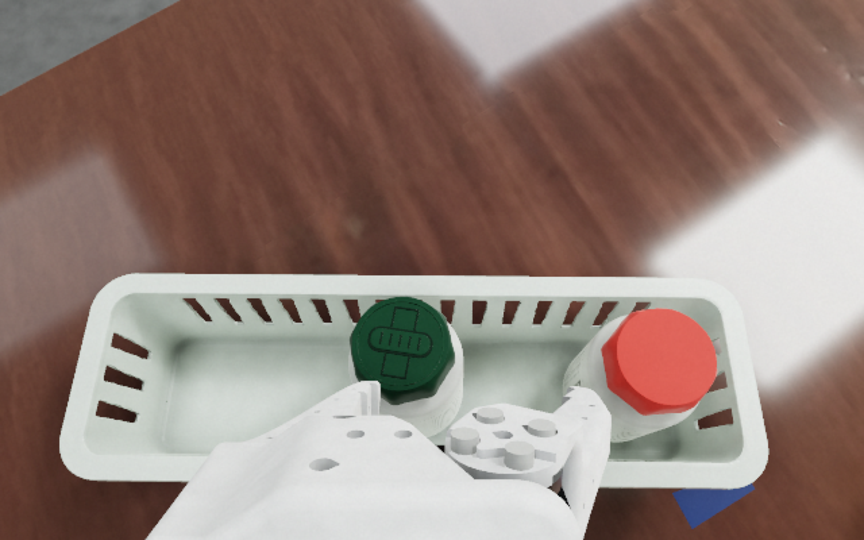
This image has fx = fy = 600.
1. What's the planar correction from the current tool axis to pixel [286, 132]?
Left 8.3 centimeters; up 8.5 centimeters
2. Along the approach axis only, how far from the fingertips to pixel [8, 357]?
10.7 centimeters
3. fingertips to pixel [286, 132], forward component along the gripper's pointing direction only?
17.6 centimeters
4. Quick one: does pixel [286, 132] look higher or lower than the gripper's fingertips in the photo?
Higher
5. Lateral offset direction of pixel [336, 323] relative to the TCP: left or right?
Left
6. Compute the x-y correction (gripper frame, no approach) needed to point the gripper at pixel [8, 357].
Left 20.9 centimeters; down 2.6 centimeters
